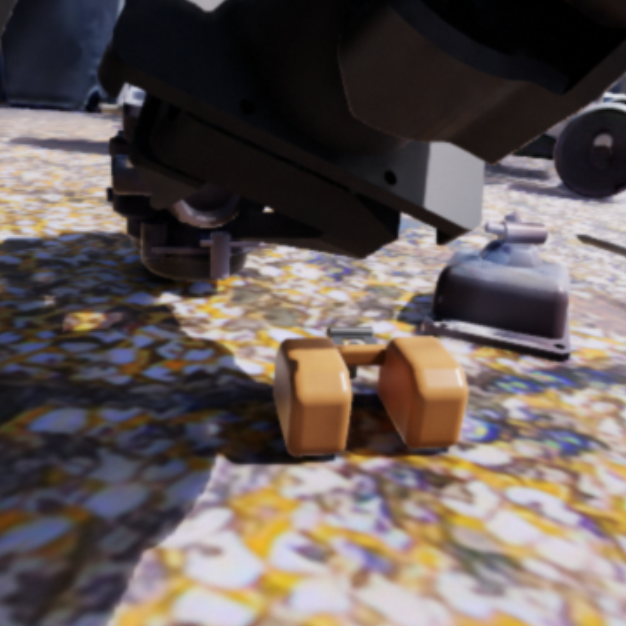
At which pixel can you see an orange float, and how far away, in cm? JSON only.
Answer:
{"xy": [303, 372], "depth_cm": 17.2}

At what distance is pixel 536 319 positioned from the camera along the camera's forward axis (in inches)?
10.12

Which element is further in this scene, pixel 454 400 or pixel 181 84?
pixel 454 400

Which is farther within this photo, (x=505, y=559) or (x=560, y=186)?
(x=560, y=186)

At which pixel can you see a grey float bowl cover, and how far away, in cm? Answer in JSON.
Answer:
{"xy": [480, 306], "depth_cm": 26.3}

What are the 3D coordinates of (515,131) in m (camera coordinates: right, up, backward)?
(0.045, 0.040, -0.140)

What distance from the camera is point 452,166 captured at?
6.97 inches

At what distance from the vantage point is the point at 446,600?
0.137 metres

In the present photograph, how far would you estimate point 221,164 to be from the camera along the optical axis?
0.163 meters

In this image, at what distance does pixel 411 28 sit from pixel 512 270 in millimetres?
170

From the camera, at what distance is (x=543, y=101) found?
0.428 ft

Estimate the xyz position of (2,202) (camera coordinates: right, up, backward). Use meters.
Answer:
(-0.183, 0.066, -0.400)

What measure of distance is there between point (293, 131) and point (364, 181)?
0.85 inches

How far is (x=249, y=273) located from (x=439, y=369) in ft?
0.508

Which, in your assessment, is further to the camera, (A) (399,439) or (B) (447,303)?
(B) (447,303)

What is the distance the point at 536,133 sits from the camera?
0.140 meters

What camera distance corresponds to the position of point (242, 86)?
5.85 inches

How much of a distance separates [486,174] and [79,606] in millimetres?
609

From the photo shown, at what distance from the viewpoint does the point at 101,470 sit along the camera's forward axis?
170mm
